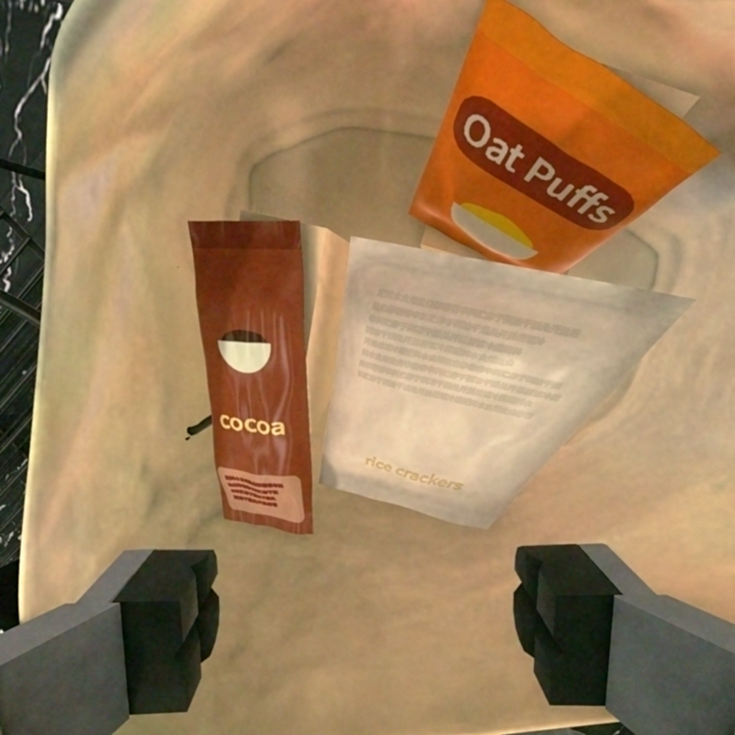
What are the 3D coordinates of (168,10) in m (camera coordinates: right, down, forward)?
(-0.044, -0.079, 0.108)

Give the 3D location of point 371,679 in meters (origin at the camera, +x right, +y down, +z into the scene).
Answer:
(0.001, 0.101, 0.157)

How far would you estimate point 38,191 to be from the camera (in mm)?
390

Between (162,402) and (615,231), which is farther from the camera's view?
(615,231)

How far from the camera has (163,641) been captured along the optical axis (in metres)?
0.069

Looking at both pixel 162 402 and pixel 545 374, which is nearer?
pixel 545 374

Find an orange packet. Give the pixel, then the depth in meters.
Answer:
[581,133], 0.196 meters

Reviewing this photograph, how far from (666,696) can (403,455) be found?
125 millimetres

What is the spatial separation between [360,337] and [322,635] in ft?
0.368

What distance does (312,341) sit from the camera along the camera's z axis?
19.8 centimetres

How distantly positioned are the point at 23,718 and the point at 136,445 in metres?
0.140

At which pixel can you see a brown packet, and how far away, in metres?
[248,369], 0.183 metres

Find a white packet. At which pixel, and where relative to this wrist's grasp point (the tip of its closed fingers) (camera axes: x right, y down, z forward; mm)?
(440,386), offset (26, -31, 85)

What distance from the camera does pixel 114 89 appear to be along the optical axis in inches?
4.51

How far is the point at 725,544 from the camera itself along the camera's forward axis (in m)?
0.139

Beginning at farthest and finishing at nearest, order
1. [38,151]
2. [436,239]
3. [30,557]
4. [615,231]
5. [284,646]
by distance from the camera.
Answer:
[38,151], [436,239], [615,231], [284,646], [30,557]

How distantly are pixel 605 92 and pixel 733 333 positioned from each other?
0.388 ft

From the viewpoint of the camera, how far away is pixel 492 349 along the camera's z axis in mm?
163

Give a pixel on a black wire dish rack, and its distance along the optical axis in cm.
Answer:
[30, 311], 20.2 cm

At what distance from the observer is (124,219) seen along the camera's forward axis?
181mm

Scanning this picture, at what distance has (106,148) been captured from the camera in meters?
0.134
